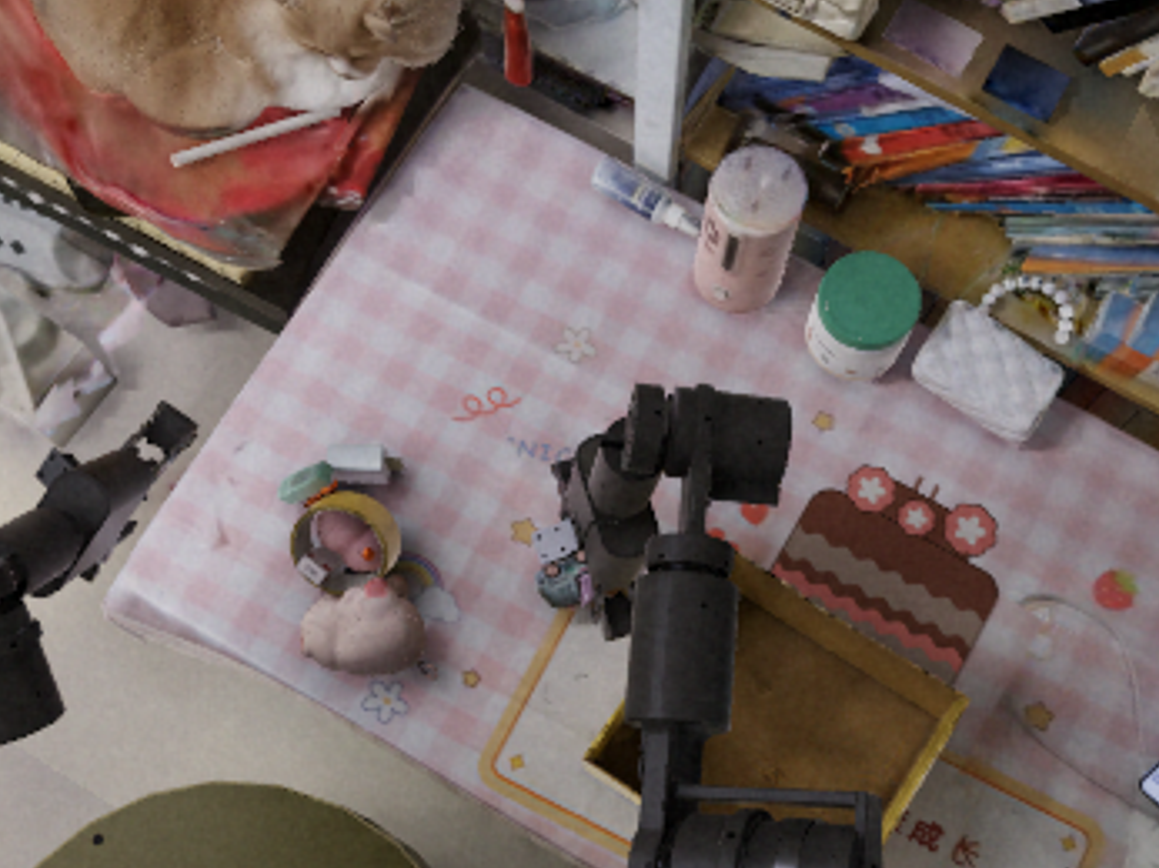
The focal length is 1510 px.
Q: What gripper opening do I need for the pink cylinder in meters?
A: 0.08 m.
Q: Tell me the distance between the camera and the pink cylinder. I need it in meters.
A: 1.28 m.
